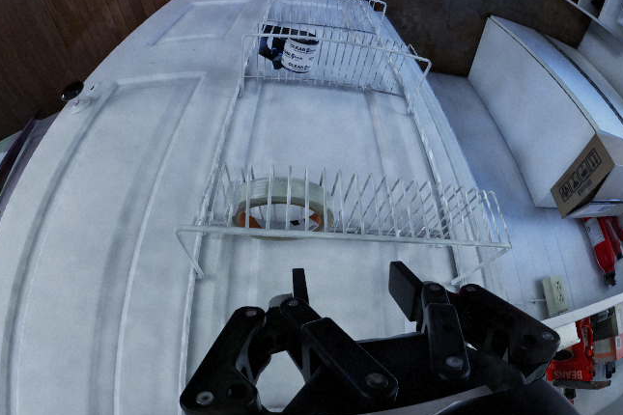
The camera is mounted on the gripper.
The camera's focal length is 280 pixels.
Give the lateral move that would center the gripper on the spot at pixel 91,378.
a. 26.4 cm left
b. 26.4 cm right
a. 26.4 cm left

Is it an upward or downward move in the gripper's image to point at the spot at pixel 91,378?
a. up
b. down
b. down

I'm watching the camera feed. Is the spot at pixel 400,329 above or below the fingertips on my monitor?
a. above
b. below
b. below

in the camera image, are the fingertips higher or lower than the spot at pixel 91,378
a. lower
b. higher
b. higher

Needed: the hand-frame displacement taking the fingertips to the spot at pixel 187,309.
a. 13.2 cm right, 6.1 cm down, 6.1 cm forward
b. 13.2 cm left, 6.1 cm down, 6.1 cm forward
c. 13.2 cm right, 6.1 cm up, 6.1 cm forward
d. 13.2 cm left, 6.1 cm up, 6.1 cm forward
b. 13.2 cm left, 6.1 cm down, 6.1 cm forward

